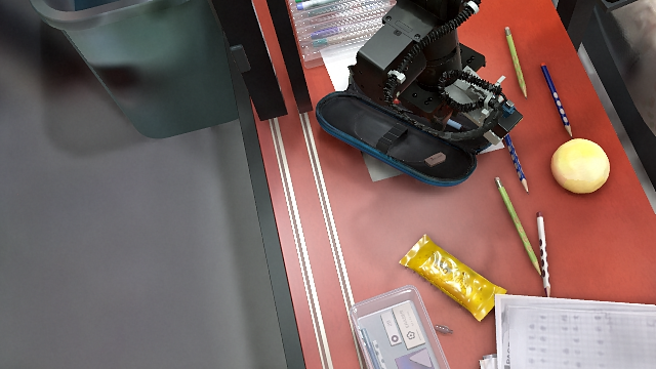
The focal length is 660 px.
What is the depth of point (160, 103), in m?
1.736
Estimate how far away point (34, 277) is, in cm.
175.3
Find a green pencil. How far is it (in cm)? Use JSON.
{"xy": [518, 75], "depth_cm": 95.0}
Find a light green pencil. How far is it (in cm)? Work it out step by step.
Location: (529, 252)
Opposite edges: (496, 177), (541, 277)
Size in pixels = sqrt((541 - 496)**2 + (277 - 177)**2) = 110 px
Actual size ~ 14.4 cm
Distance = focal length * actual size / size in pixels = 660 * 14.4 / 110 = 86.4 cm
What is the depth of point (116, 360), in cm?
163.3
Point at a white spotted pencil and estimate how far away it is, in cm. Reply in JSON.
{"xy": [542, 252], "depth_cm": 83.6}
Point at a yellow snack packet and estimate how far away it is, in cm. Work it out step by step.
Location: (429, 254)
Opposite edges: (442, 290), (462, 263)
Size in pixels = sqrt((462 - 442)**2 + (290 - 263)**2) = 34 px
Actual size ~ 4.4 cm
Distance = focal length * actual size / size in pixels = 660 * 4.4 / 34 = 85.4 cm
